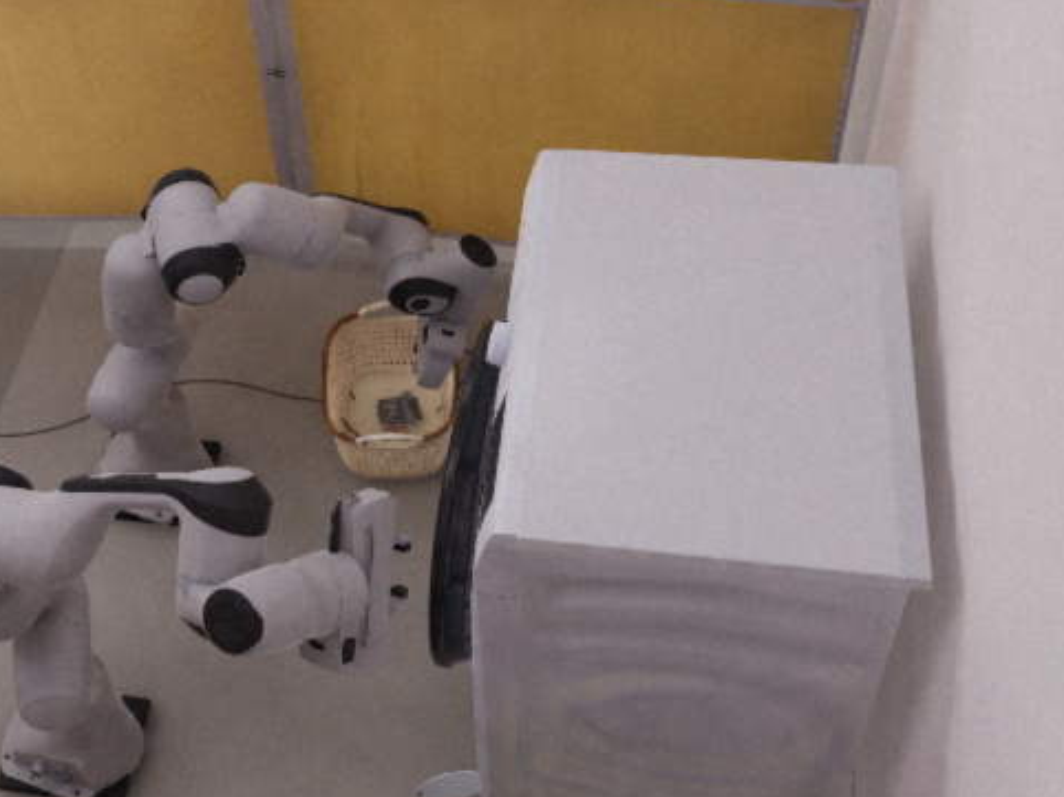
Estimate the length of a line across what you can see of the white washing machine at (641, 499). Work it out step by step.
True size: about 56.9 cm
Edge pixels: (441, 489), (926, 515)
Size in pixels = sqrt((926 - 441)^2 + (515 - 489)^2) = 486 px
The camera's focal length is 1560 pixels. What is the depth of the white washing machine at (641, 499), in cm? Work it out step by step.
Distance = focal length * true size / size in pixels = 1560 * 56.9 / 486 = 182.6 cm
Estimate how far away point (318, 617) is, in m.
1.66
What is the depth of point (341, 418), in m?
2.83
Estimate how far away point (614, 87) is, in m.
2.64
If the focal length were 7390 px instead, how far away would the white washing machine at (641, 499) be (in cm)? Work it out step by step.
Distance = focal length * true size / size in pixels = 7390 * 56.9 / 486 = 865.2 cm
